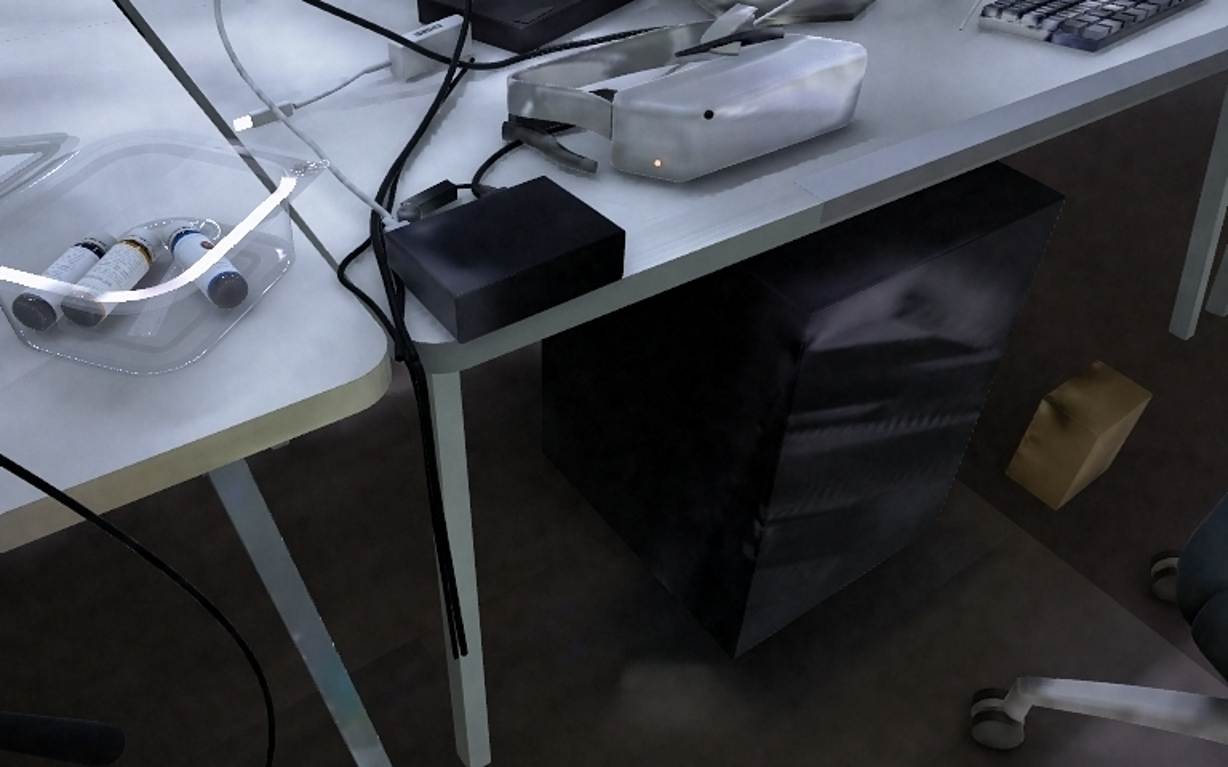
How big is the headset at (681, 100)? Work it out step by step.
Real size ≈ 27.9 cm
Edge pixels: (529, 146), (863, 46)
Size in the image = √((863 − 529)² + (146 − 46)²) = 349 px
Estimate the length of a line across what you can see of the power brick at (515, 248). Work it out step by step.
Real size ≈ 13.6 cm
Edge pixels: (406, 287), (607, 217)
Size in the image = √((607 − 406)² + (287 − 217)²) = 213 px
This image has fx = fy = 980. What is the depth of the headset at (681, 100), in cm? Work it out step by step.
Depth = focal length × real size / size in the image = 980 × 27.9 / 349 = 78.3 cm
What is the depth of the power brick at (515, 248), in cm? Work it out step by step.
Depth = focal length × real size / size in the image = 980 × 13.6 / 213 = 62.6 cm
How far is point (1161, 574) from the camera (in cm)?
134.6
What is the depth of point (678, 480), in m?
1.202
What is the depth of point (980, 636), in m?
1.308
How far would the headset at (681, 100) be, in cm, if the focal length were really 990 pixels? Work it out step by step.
Depth = focal length × real size / size in the image = 990 × 27.9 / 349 = 79.1 cm
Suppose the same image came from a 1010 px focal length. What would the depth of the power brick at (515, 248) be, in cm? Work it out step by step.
Depth = focal length × real size / size in the image = 1010 × 13.6 / 213 = 64.5 cm
